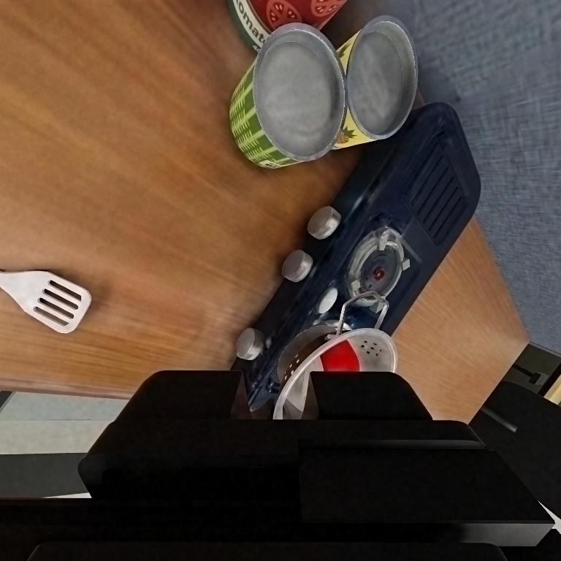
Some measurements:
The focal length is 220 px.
**Question:** From where this photo was taken, how far away is the white slotted spatula at pixel [17, 287]? Use cm. Digits only.
**Answer:** 13.9

**Question:** which one closer to camera, the point at [231, 169] or the silver metal colander at pixel [319, 341]?
**Answer:** silver metal colander at pixel [319, 341]

**Question:** What is the range offset of the point at [459, 199] behind the point at [386, 96]? Use cm. Digits only.
**Answer:** 8.3

**Question:** From the camera, how far is the point at [167, 221]? Use cm. Digits only.
**Answer:** 16.5

**Question:** What distance separates the point at [32, 258] from the camera? Use cm. Digits only.
**Answer:** 13.9

**Question:** Order the point at [208, 285] and the point at [165, 113] by distance to the camera: which is closest?
**Answer:** point at [165, 113]

